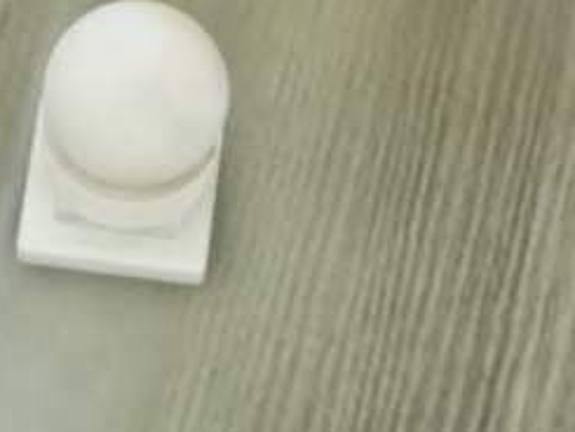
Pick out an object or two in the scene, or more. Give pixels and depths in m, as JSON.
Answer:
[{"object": "light wooden ball", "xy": [139, 97], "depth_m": 0.498}]

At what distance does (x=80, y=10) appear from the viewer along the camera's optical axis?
0.59 m

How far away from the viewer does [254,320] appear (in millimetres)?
559

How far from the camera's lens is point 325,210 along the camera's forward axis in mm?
573

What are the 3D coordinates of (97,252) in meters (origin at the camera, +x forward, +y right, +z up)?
(0.550, -0.045, -0.009)

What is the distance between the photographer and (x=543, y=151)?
587 mm

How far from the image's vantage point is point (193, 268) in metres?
0.55

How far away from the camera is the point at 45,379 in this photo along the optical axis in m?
0.55

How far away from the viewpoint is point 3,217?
0.56 metres

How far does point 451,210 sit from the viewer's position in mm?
577

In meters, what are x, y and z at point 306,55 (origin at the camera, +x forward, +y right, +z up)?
(0.590, 0.005, 0.040)
